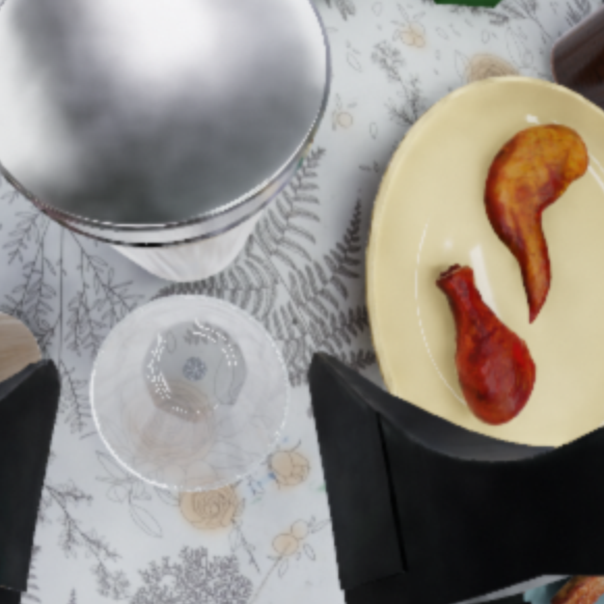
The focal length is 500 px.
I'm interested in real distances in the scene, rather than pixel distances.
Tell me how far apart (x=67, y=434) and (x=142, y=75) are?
18.2 cm

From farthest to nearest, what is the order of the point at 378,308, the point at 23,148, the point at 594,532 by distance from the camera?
1. the point at 378,308
2. the point at 23,148
3. the point at 594,532

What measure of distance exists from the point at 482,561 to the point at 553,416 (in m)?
0.214

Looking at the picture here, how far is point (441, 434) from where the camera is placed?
8.5 centimetres

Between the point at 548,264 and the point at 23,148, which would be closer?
the point at 23,148

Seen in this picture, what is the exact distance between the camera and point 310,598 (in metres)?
0.221

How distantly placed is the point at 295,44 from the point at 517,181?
182 millimetres

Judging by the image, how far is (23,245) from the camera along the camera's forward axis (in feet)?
0.651

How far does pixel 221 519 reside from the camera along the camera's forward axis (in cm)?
21.3

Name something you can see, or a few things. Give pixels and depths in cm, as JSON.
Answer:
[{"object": "clear cup", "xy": [158, 370], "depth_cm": 20.2}]

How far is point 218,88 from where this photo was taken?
69 mm

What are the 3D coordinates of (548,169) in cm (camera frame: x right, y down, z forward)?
(12.0, -6.4, 21.9)

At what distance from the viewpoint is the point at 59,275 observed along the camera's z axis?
201 mm

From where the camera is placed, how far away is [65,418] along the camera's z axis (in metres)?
0.201

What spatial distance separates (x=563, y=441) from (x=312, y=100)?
0.240m

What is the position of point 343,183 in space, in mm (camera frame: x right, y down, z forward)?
(20, -54, 226)

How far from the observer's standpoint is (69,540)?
19.9 cm

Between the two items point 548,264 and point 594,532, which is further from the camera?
point 548,264
